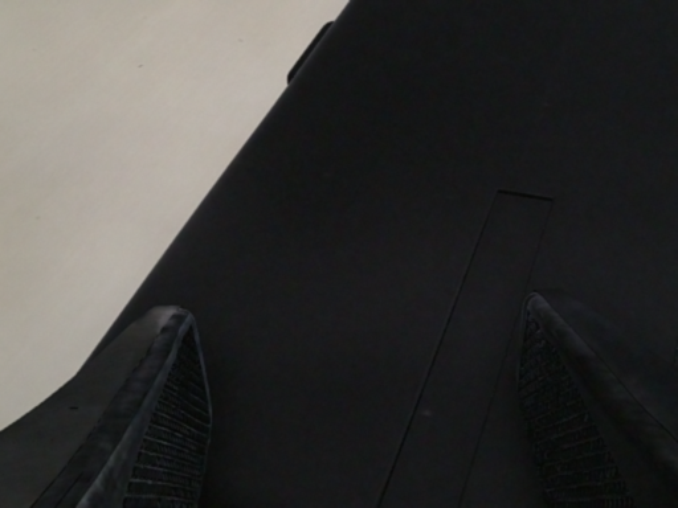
the point at <78, 102> z-depth: 29 cm
farther from viewpoint the point at <359, 422> vs the point at <468, 121>: the point at <468, 121>
the point at <494, 294> or the point at <56, 475> farther away: the point at <494, 294>
the point at <386, 35> distance to camera: 20 cm
the point at <321, 468> distance from lens: 12 cm
